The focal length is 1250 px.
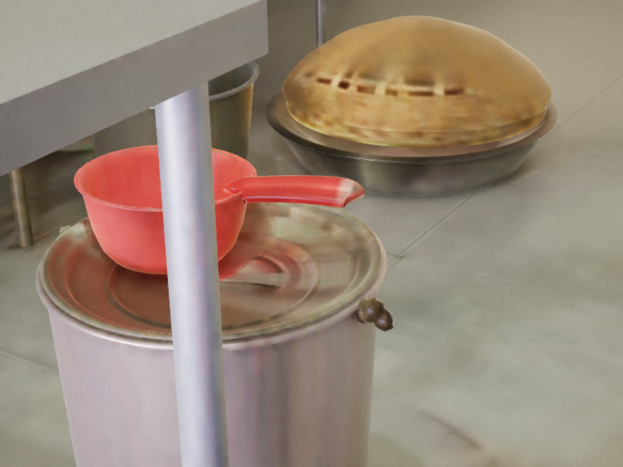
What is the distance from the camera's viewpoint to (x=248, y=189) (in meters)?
1.206

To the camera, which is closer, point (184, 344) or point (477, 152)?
point (184, 344)

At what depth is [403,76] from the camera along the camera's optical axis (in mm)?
2434

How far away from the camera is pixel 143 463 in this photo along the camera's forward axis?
114.9cm

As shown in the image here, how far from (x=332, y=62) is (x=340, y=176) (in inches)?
9.44

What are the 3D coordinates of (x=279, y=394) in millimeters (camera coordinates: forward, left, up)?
(1115, 29, -143)

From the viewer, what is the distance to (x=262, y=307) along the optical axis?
1182 mm

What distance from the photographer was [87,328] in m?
1.099

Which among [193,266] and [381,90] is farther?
[381,90]

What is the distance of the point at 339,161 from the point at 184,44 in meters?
1.650

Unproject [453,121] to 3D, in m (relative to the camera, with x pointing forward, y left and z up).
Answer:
(2.390, -0.271, 0.216)

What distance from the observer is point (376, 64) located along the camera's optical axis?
8.090ft

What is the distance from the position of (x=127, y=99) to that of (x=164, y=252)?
45.5cm

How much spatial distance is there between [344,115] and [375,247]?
1.236m

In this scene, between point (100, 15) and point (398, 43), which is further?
point (398, 43)

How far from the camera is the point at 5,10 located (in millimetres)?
836

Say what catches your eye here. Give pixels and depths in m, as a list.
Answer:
- golden-brown dome [404,100]: 2.404 m

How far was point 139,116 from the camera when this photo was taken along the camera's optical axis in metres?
2.081
